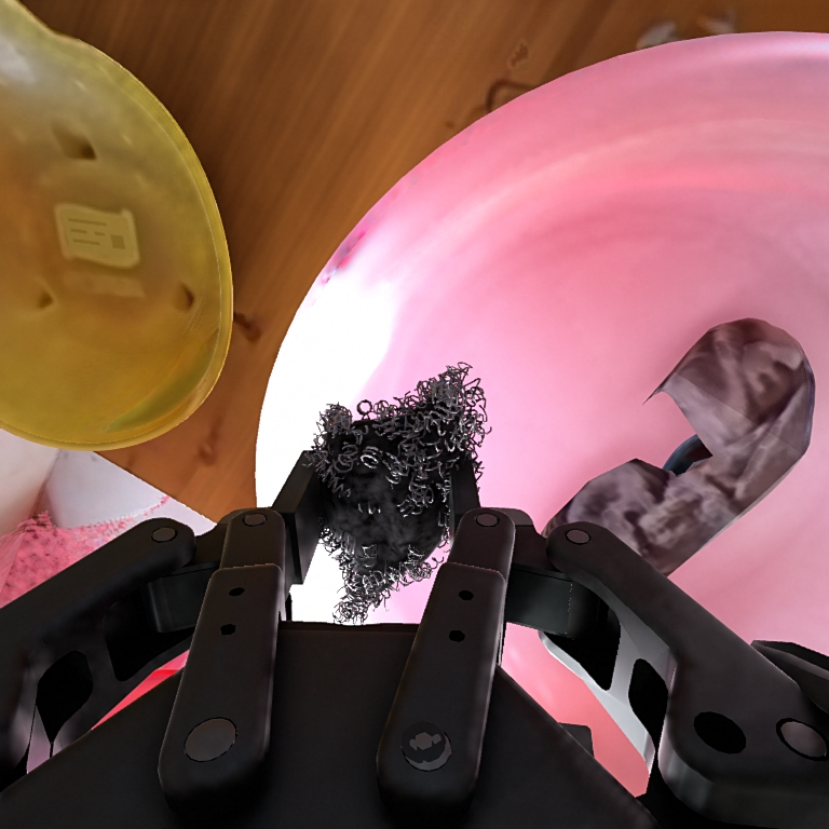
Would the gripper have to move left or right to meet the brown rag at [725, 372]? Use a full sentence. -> The brown rag at [725, 372] is positioned to the gripper's right.
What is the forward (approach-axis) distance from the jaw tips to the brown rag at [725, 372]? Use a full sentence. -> The forward offset of the brown rag at [725, 372] from the gripper's fingertips along the gripper's pointing direction is 103mm.
